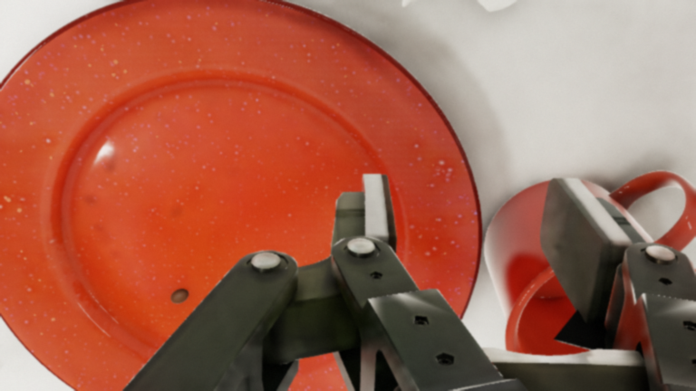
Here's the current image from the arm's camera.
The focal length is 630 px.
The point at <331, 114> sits fourteen centimetres from the gripper's fingertips.
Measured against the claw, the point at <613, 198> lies right.
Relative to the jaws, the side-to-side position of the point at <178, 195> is twelve centimetres left.
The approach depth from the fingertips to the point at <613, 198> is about fourteen centimetres.
